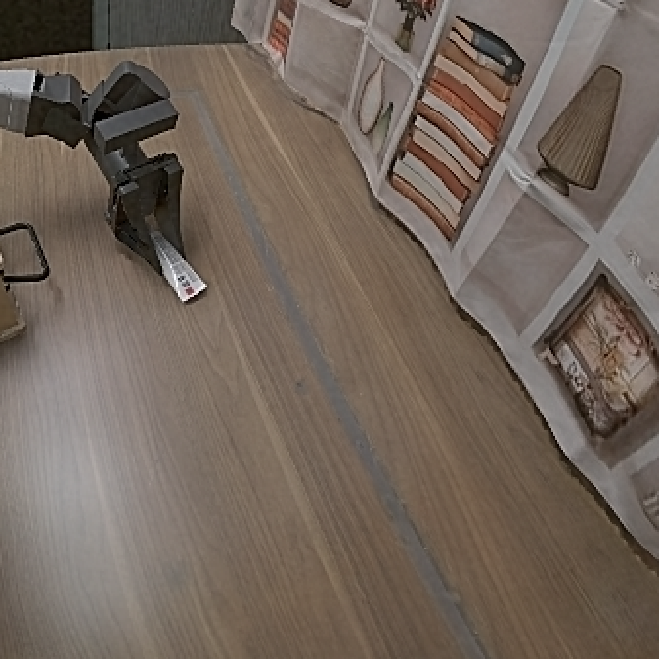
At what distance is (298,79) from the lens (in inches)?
35.31

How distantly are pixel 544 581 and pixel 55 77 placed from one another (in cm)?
76.5

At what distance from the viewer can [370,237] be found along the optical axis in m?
0.720

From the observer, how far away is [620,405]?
0.458 meters

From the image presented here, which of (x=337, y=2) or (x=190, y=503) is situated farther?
(x=337, y=2)

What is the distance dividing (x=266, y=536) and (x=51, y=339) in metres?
0.305

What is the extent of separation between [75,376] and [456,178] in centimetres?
49.7

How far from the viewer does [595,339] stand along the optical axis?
494 millimetres

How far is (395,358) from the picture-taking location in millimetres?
604

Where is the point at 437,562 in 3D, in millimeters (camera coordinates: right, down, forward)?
(99, 225, 467)

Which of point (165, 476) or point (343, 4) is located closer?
point (165, 476)

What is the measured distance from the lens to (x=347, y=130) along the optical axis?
2.763 ft

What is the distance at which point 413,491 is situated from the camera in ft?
1.668

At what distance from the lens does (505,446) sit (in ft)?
1.831

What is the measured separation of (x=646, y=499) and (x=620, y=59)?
42.4 cm

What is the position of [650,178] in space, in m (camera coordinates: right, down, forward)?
(0.289, -0.126, 0.398)

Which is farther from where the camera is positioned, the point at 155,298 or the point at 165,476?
the point at 155,298

